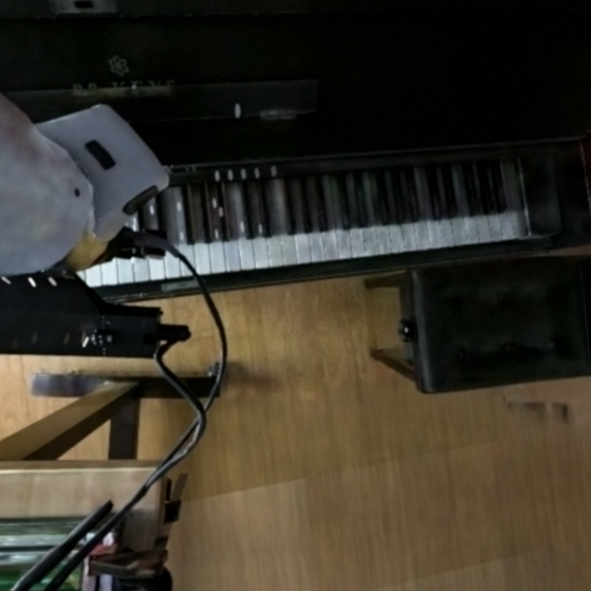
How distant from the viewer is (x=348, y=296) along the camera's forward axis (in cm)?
131.2

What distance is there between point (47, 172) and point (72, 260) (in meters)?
0.076

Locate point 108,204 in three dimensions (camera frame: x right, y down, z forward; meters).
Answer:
(-0.123, -0.060, 0.208)

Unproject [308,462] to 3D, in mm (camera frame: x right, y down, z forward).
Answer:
(51, 670, 1294)

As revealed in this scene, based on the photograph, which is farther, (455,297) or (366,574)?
(366,574)

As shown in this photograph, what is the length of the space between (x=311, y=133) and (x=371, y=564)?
5.313ft

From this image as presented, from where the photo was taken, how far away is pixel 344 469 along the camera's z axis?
131.2cm

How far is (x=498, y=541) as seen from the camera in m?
1.392

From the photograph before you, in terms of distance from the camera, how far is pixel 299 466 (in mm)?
1290

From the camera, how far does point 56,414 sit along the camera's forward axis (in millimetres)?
798

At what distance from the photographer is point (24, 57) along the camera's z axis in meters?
0.336

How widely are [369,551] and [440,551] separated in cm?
30.9

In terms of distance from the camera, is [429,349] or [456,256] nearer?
[456,256]

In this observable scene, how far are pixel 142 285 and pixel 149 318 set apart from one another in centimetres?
31.2

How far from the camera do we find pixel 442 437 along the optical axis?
1361 mm

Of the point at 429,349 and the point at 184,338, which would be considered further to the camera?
the point at 429,349

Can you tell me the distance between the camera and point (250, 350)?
4.153 ft
